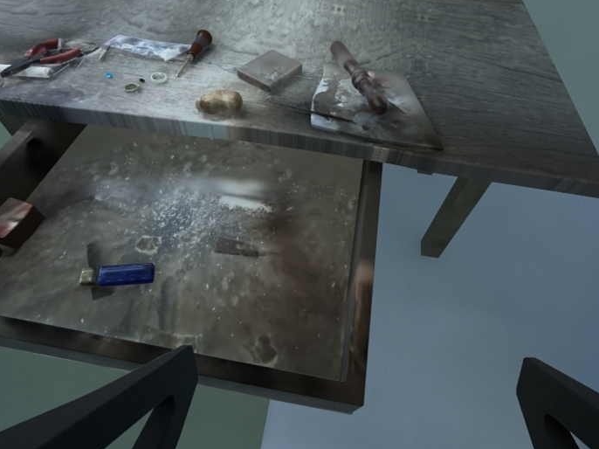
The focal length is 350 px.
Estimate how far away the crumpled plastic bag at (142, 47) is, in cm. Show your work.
True span ≈ 11.4 cm
Endpoints: (104, 42), (181, 53)
Apparent span = √((181 - 104)² + (53 - 42)²) = 78 px
Depth = focal length · true span / apparent span = 350 · 11.4 / 78 = 51.2 cm
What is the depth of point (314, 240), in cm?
48.6
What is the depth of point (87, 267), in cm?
41.5
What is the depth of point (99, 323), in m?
0.39
